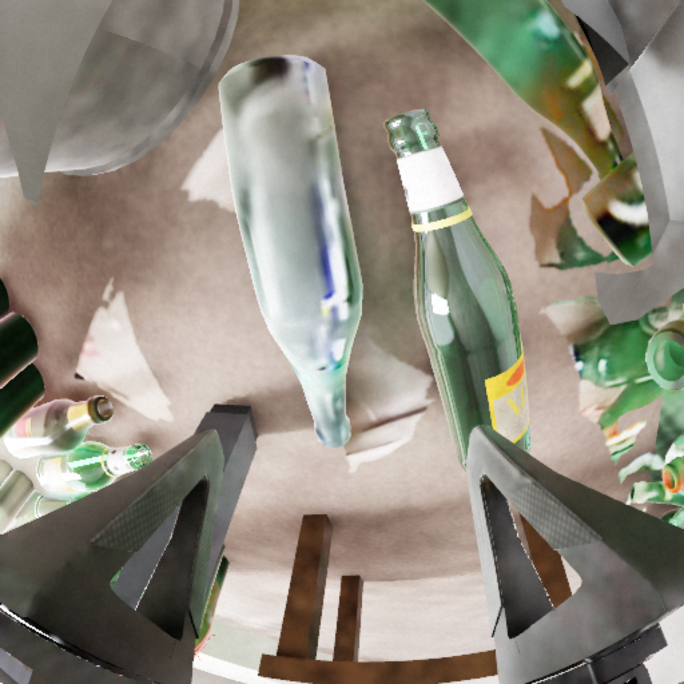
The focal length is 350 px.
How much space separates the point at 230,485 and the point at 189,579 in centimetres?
19.0

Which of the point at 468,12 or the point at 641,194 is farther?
the point at 641,194

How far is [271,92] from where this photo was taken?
136 millimetres

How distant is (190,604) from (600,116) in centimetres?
28.9

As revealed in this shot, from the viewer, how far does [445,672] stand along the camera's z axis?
0.603 feet

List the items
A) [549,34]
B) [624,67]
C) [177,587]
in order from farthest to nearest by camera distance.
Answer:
[549,34], [177,587], [624,67]

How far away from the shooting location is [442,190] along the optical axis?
0.554ft

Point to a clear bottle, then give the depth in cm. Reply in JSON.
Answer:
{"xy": [261, 160], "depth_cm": 15.4}

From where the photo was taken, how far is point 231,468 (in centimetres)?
25.3

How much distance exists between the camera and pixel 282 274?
18.4 centimetres

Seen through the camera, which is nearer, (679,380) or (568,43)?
(679,380)

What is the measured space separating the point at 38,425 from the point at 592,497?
48.5 centimetres

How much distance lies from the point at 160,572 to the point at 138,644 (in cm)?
2.9

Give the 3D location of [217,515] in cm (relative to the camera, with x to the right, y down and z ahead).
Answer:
(-9.0, 12.5, 21.9)

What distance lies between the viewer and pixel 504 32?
4.49 inches

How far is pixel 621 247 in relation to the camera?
0.158 meters

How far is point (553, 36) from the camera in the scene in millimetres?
106

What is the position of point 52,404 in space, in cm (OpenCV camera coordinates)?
(-34.4, 7.4, 31.0)
